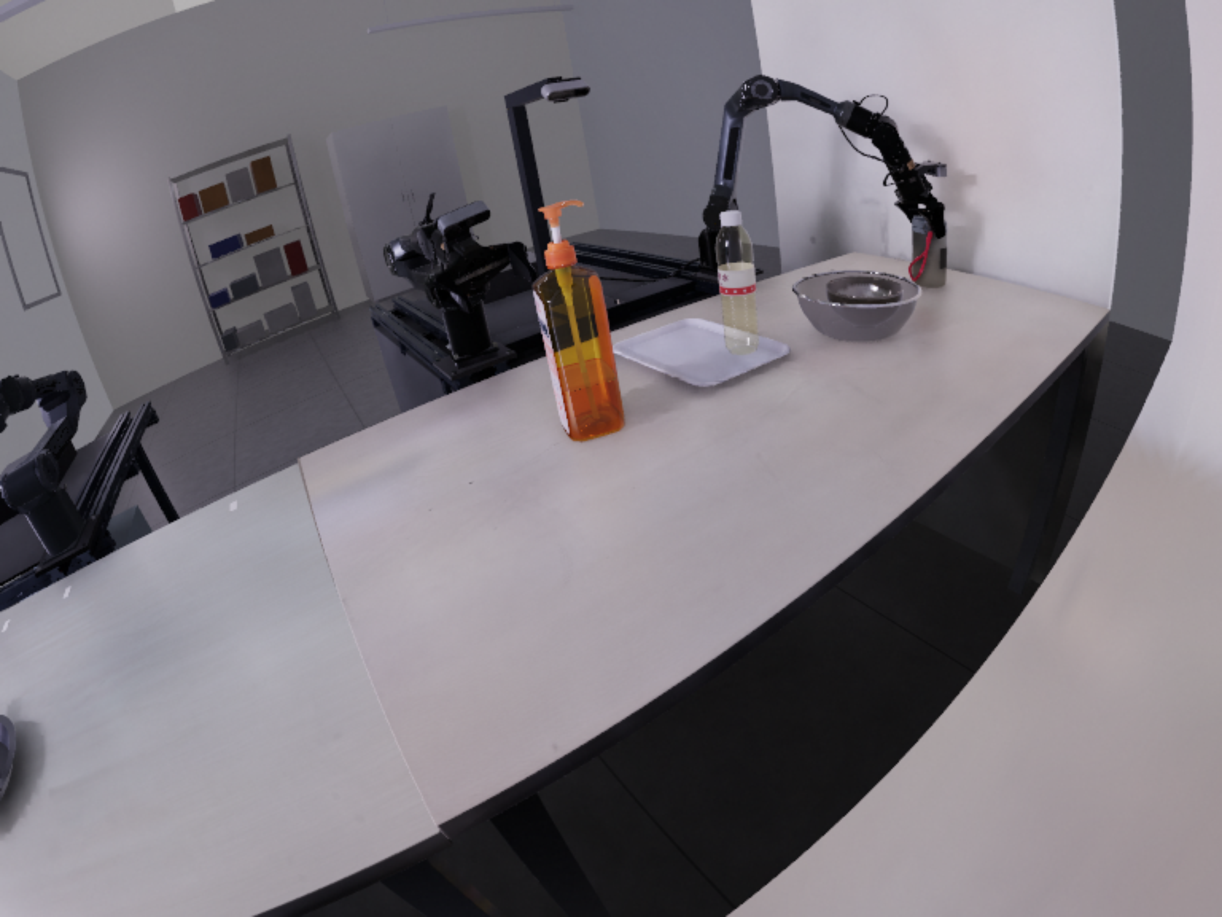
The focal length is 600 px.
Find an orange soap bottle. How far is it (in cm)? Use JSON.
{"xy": [583, 343], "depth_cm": 68.2}
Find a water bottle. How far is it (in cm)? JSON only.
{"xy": [731, 276], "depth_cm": 83.6}
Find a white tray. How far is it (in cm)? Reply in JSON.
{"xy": [708, 365], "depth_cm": 88.7}
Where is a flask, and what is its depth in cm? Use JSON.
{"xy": [933, 276], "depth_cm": 108.4}
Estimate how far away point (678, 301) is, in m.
1.272
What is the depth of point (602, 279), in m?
1.472
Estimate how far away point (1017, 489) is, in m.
1.272
